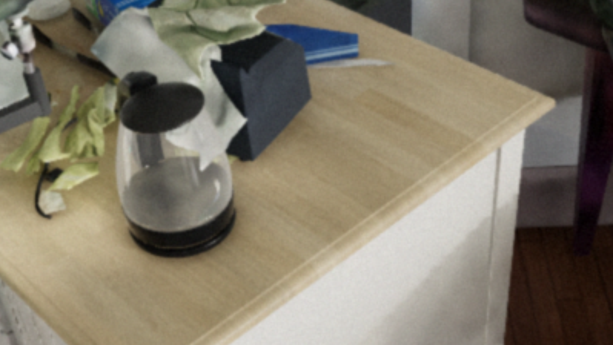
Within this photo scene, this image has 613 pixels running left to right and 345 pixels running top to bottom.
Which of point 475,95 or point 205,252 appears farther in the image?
point 475,95

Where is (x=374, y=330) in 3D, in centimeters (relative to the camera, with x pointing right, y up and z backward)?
(10.5, -24.7, -155.9)

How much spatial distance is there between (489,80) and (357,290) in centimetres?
40.3

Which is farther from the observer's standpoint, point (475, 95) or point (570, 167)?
point (570, 167)

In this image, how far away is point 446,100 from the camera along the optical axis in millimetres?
1565

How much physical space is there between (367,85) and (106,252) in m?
0.521

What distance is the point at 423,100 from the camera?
156.9cm

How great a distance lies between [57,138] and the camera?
56.41 inches

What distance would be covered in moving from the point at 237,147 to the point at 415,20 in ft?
2.961

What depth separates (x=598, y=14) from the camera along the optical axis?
1.851 meters

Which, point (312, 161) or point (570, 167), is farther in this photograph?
point (570, 167)

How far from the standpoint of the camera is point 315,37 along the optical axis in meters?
1.636

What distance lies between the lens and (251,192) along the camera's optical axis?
142.5cm

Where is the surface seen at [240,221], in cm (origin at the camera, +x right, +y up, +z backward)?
(-9.2, -6.9, -137.8)

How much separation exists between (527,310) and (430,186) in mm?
1076

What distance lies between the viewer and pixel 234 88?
4.492 ft

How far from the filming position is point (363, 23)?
69.13 inches
